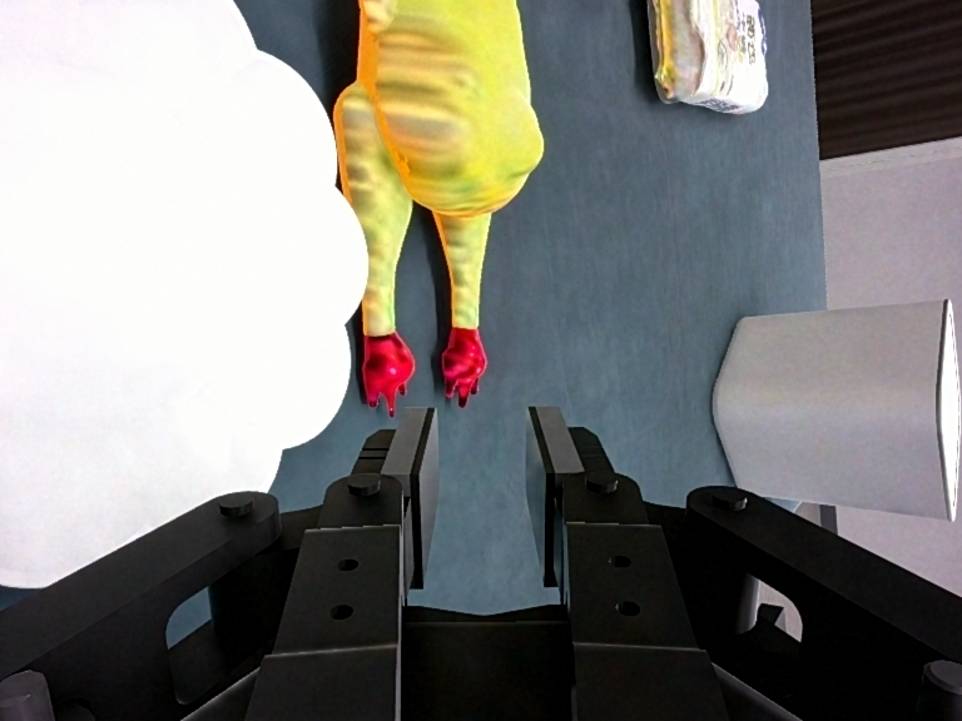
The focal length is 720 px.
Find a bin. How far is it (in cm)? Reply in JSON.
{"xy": [871, 431], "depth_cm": 52.0}
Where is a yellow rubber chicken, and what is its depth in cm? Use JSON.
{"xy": [415, 107], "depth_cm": 24.5}
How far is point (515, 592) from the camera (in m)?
0.36
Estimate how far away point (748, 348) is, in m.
0.61
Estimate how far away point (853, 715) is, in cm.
8.6
